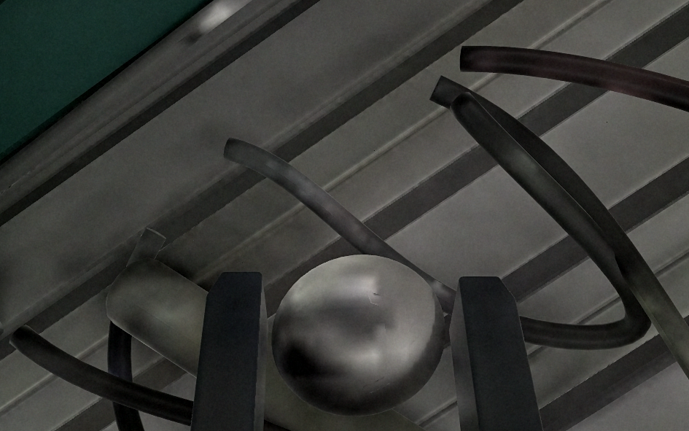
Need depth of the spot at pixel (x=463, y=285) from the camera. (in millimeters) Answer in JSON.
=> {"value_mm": 118}
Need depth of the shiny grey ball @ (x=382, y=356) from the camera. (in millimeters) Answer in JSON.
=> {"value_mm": 110}
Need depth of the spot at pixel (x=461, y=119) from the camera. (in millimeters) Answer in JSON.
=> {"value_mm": 134}
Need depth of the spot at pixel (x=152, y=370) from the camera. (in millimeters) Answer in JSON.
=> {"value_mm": 180}
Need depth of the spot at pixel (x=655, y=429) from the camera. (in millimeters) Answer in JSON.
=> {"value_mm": 154}
